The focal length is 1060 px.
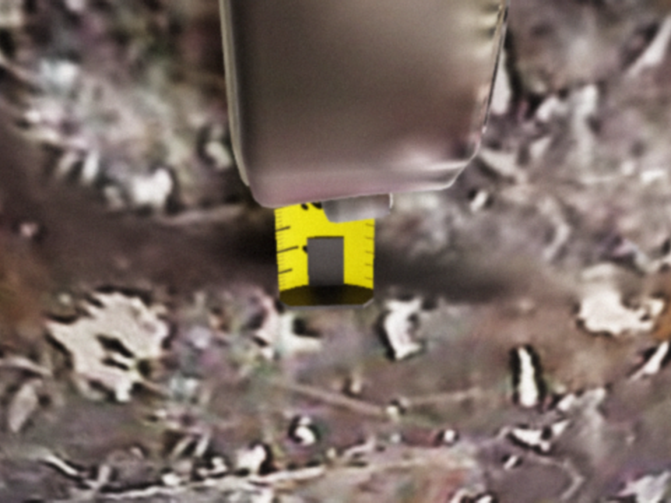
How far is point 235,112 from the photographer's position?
123 millimetres

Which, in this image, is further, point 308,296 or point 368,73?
point 308,296

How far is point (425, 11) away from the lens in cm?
11.1

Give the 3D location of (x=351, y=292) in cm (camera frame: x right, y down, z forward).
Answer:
(0.3, 0.8, 20.3)

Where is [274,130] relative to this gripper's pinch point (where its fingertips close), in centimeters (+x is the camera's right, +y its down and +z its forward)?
(-0.6, -2.1, 3.4)

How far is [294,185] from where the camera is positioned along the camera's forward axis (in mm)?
135

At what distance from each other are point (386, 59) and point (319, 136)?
0.01 meters

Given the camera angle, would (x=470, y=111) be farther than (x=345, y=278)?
No

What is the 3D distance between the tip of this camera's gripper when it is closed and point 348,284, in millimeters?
118

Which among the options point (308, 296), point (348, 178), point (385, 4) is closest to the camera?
point (385, 4)

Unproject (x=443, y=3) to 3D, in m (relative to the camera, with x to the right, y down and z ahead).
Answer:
(0.011, -0.026, 0.111)

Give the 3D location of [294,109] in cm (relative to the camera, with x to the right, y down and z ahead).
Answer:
(-0.5, -1.6, 11.9)

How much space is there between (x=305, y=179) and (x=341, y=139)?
1.1 cm

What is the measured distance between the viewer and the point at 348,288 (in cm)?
20.4

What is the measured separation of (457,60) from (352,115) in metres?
0.01

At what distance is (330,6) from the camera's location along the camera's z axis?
0.364 ft

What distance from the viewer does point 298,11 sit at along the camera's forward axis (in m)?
0.11

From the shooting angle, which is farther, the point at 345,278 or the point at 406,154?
the point at 345,278

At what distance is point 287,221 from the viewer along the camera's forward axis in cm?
19.4

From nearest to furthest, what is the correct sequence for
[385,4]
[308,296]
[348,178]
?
1. [385,4]
2. [348,178]
3. [308,296]

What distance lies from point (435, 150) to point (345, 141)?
0.036 ft

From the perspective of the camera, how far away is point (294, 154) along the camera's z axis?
0.406ft

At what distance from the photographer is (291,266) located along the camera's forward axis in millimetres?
201
